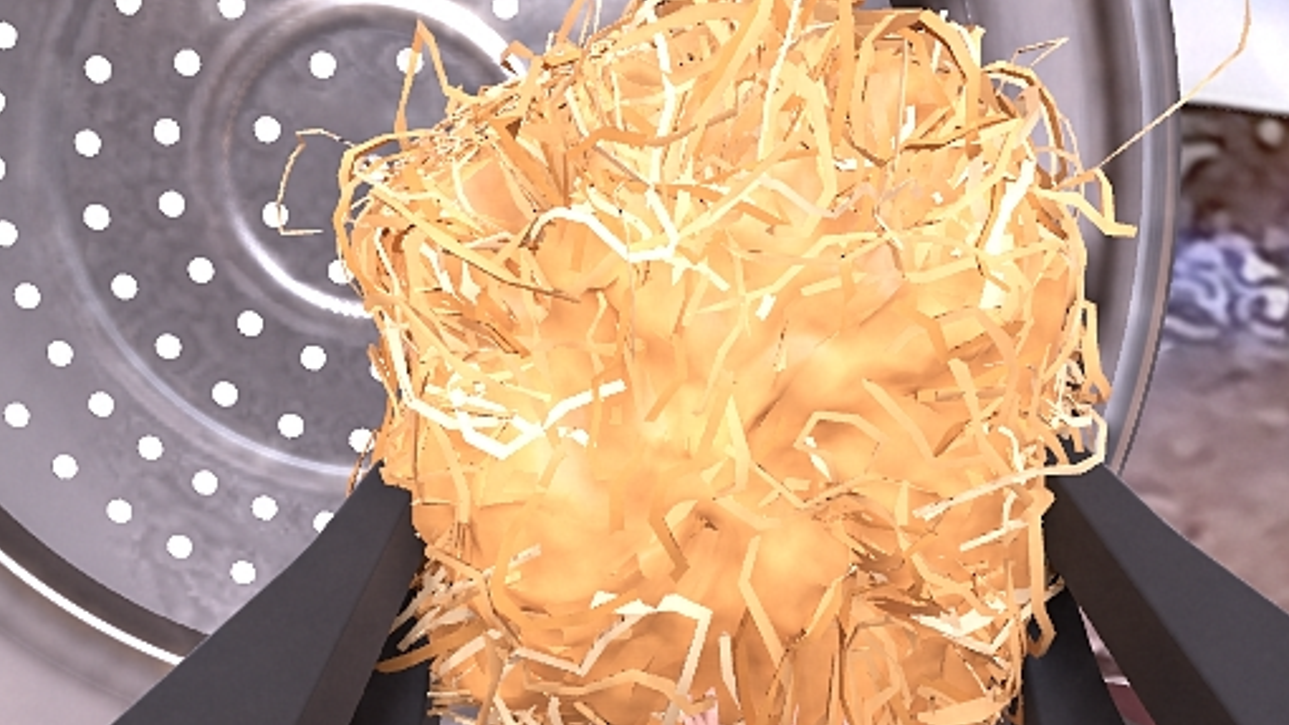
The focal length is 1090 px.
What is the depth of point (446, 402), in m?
0.106
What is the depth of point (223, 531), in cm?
27.2
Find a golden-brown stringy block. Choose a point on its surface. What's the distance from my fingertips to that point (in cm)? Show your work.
Where the fingertips would meet: pixel (717, 414), depth ≈ 13.6 cm
Golden-brown stringy block: pixel (767, 395), depth ≈ 10.1 cm
Ahead = object depth − fingertip depth = 10.1 − 13.6 = -3.5 cm
Right of the fingertips ≈ 0.3 cm
Down from the fingertips ≈ -0.7 cm
Straight-line distance = √(ahead² + right² + down²) = √((-3.5)² + 0.3² + (-0.7)²) = 3.6 cm
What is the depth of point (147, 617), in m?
0.276
